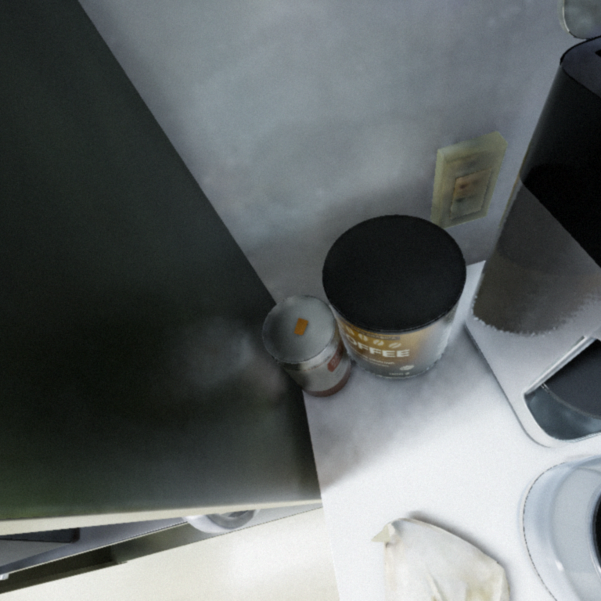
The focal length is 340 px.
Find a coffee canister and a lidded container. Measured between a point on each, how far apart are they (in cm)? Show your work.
Coffee canister: at (411, 354), depth ≈ 40.8 cm
Lidded container: at (325, 378), depth ≈ 42.7 cm
Difference in the image plane ≈ 10.9 cm
Depth difference = 42.7 - 40.8 = 1.9 cm
Total distance = √(difference in the image plane² + depth difference²) = √(10.9² + 1.9²) = 11.1 cm
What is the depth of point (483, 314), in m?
0.423
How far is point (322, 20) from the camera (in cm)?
28.1
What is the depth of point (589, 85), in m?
0.193
